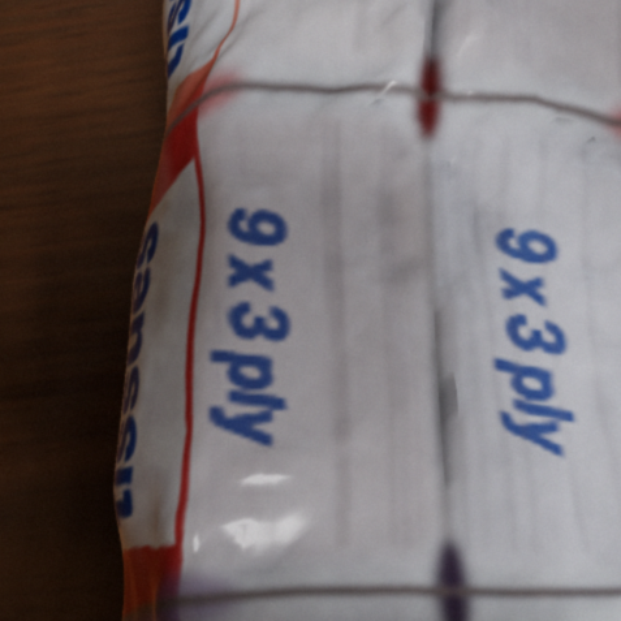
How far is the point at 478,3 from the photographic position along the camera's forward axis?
0.121m

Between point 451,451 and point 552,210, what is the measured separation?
31mm

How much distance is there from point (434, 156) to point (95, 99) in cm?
10.5

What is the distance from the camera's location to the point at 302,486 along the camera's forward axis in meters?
0.100

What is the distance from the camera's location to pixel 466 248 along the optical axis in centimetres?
11.5

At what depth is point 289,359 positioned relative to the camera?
0.348ft

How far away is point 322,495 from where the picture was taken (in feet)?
0.329

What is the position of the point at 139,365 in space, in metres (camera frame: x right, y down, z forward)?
(-0.018, 0.006, 0.112)

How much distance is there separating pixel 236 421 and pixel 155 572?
1.7 cm

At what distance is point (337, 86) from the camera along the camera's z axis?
119mm

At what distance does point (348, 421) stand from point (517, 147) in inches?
1.46

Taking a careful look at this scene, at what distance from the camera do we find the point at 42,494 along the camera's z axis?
171 millimetres

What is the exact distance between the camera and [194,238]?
11.3 centimetres

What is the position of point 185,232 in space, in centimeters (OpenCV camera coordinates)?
(-1.4, -0.8, 11.5)

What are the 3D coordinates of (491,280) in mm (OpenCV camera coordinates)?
(19, -3, 112)

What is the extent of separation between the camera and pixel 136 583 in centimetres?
10.7
